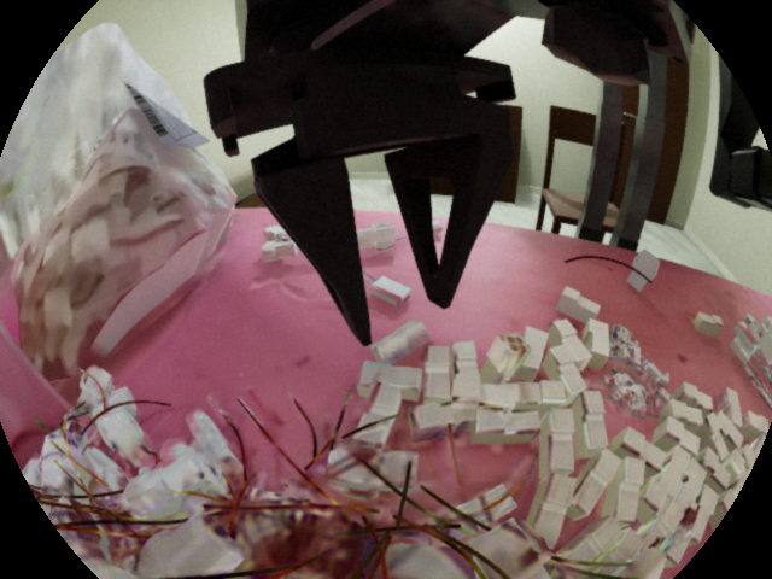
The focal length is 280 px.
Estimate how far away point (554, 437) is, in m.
0.076
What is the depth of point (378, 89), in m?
0.058
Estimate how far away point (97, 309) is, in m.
0.106
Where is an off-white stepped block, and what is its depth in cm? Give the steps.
Location: (408, 337)
Edge pixels: (375, 358), (425, 327)
Apparent size = √((425 − 375)² + (358 − 327)²) = 59 px
Real size ≈ 2.6 cm
Depth = focal length × real size ÷ apparent size = 280 × 2.6 ÷ 59 = 12.3 cm
